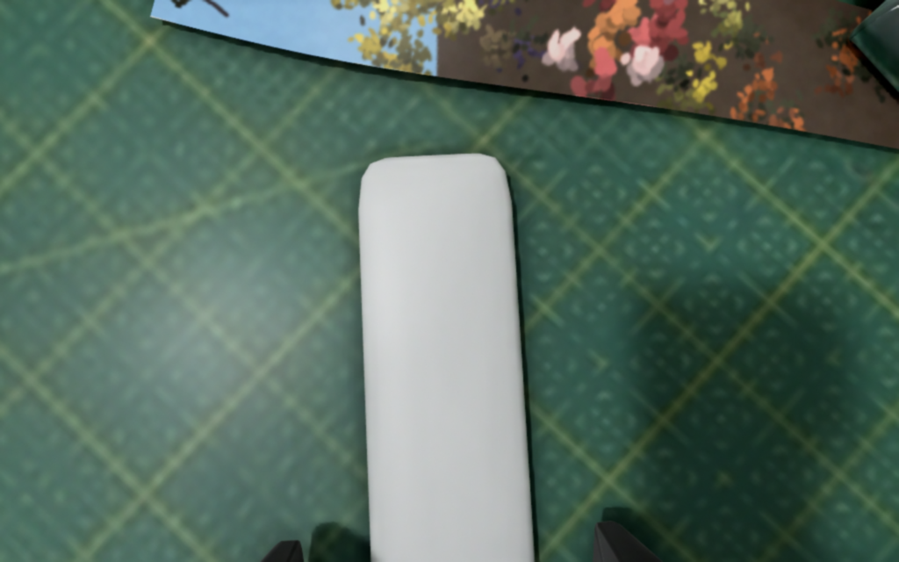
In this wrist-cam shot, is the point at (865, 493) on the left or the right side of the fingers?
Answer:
right
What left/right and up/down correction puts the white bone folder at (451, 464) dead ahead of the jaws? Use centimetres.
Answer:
right by 0.1, then up by 1.2
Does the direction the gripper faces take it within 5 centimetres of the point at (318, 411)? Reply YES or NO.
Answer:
YES.
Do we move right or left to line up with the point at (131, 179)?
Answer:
left
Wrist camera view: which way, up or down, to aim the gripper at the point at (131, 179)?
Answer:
up
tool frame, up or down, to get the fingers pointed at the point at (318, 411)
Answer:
up
